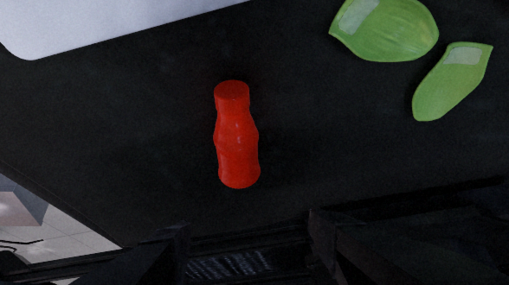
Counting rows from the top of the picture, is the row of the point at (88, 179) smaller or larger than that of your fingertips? The row number is smaller for the point at (88, 179).
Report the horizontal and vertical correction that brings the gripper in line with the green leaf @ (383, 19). Approximately 0.068m to the right and 0.088m up.
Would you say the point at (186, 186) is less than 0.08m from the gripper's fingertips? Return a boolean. false
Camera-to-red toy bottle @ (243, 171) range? Roughly 0.204m.
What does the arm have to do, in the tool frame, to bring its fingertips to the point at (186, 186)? Move the gripper 0.048m to the left, 0.050m down and 0.119m forward.
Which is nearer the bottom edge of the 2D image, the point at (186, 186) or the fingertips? The fingertips are nearer the bottom of the 2D image than the point at (186, 186).
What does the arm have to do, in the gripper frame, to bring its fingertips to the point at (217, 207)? In gripper coordinates, the offset from the fingertips to the point at (217, 207) is 0.022m to the left, 0.086m down and 0.140m forward.
